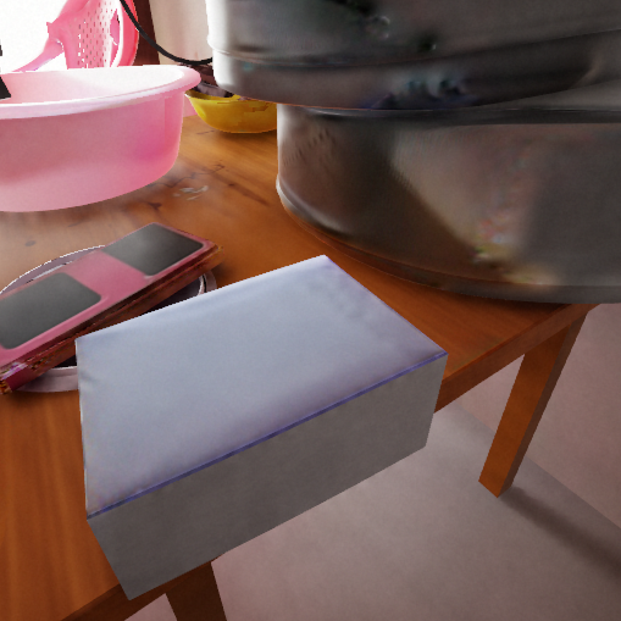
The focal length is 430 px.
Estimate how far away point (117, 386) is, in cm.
15.7
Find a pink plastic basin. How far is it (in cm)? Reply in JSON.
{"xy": [57, 138], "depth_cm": 38.8}
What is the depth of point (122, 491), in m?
0.123
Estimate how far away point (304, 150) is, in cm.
33.1
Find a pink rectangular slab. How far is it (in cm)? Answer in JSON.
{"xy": [38, 308], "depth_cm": 25.6}
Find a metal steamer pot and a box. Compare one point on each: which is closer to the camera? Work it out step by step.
Metal steamer pot: at (500, 183), depth ≈ 23.1 cm
Box: at (266, 375), depth ≈ 15.6 cm
Comparison: 15.6 < 23.1
Answer: box
